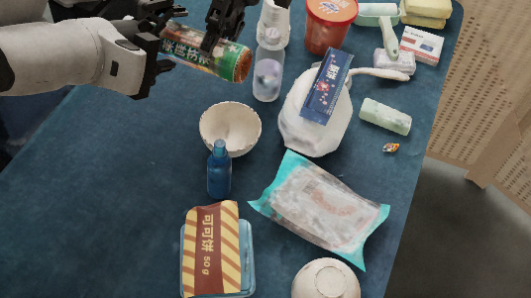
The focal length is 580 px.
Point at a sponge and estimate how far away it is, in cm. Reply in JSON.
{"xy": [426, 23], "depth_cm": 140.2}
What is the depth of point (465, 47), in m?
1.673
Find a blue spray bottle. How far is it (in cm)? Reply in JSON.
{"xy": [216, 170], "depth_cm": 97.5}
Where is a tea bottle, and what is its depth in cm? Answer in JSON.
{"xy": [227, 55], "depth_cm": 90.3}
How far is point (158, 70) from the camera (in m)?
0.927
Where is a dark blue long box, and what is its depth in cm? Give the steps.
Pixel: (317, 103)
Edge pixels: (314, 80), (340, 91)
Size in pixels = √((340 − 314)² + (91 − 80)²) = 28 px
Physical size ≈ 5.2 cm
Distance from the camera = focal length × physical size / size in pixels = 580 × 5.2 / 28 = 107.7 cm
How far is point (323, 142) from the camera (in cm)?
106.1
